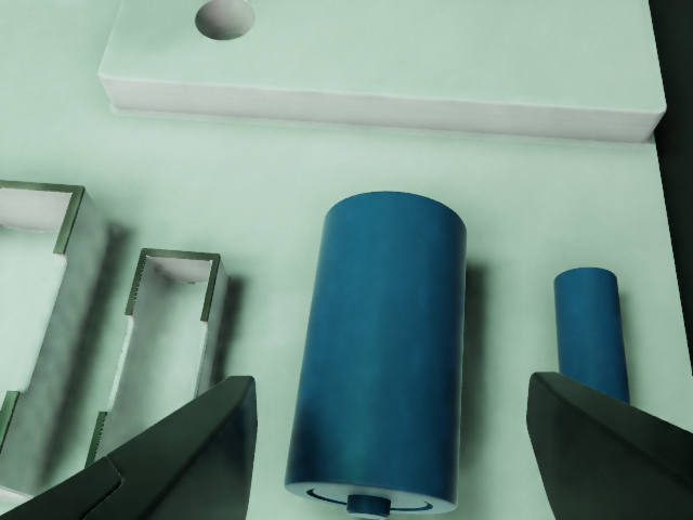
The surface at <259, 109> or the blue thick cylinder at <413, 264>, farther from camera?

The surface at <259, 109>

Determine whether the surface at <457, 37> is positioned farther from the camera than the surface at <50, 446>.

Yes

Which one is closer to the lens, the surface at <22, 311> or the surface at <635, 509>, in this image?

The surface at <635, 509>

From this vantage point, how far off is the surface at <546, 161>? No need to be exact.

7 inches

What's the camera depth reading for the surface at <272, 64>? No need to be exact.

7 inches

